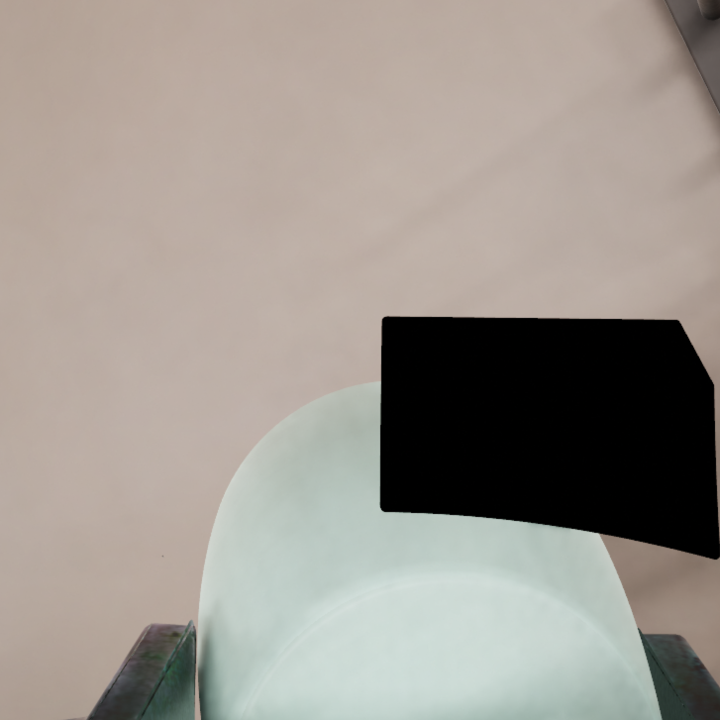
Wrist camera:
Camera distance of the spot at pixel (703,284)? (in millimetres) Just the number. 356
In three-dimensional space, how far apart are the spot at pixel (80,44) and the spot at pixel (19,126)? (in millimetres) Just the number. 48
Is the spot at pixel (442,667) nearer to the camera than the spot at pixel (80,44), or the other way round? spot at pixel (442,667)
Judge whether the spot at pixel (108,219) lies more than 240 mm away from the camera. yes
What is the true 3D distance from the spot at pixel (0,661) to the spot at pixel (108,219)? (in millimetres) Just the number. 220
Depth of the spot at pixel (19,126) from the viewer? (in millimetres) Just the number. 456
what depth is the spot at pixel (0,661) at
(in millimetres) Just the number. 498
Can you tell how far the spot at pixel (159,550) is from the camera? (in millimetres) Just the number. 456
